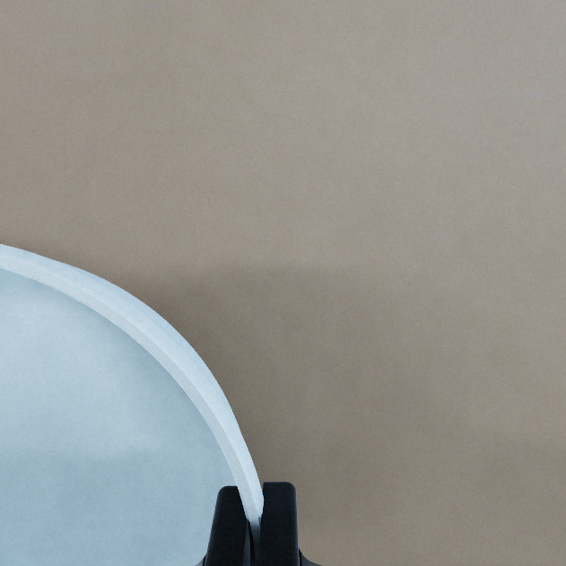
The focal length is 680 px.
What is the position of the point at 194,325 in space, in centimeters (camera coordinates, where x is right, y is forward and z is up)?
(-2.7, 20.4, -1.3)

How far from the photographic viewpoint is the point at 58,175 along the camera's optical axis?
19.6 centimetres

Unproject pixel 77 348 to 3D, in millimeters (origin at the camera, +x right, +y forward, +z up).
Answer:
(-47, 156, -15)

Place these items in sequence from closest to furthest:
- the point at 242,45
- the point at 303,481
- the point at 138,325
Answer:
the point at 138,325
the point at 242,45
the point at 303,481

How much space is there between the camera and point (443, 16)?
18.1 cm

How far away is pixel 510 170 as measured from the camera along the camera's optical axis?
0.618ft

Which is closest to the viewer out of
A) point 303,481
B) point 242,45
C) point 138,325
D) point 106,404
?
point 138,325

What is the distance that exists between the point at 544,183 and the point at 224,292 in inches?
3.76

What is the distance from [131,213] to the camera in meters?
0.197

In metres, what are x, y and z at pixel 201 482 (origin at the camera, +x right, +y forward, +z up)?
(-0.019, 0.160, -0.047)

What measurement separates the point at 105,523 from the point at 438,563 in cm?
11.1

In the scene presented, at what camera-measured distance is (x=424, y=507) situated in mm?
213

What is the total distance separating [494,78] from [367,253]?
5.8 cm

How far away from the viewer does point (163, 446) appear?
0.522ft

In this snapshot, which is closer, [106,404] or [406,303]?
[106,404]

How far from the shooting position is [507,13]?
0.180 m

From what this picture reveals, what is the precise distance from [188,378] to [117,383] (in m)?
0.048

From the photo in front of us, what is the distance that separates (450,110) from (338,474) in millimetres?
114

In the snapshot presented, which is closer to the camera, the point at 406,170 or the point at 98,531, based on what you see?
the point at 98,531

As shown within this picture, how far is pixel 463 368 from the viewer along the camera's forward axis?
20.2 cm

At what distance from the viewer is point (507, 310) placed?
19.7 centimetres

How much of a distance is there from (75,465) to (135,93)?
0.100 m

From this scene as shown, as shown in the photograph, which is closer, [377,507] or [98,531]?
[98,531]
